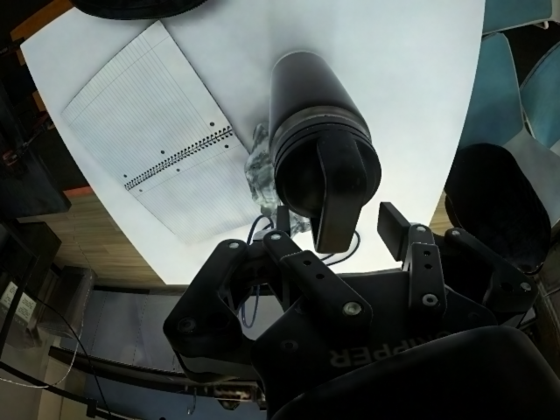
- The surface at (200, 257) is it farther from camera than the surface at (285, 252)? True or false?
- true
- How much distance separates the camera from the spiral notebook seen at (111, 106)?
- I'd say 35.1 cm.
- Which sits further from the lens, the dark water bottle seen at (297, 93) or the surface at (486, 222)?
- the surface at (486, 222)
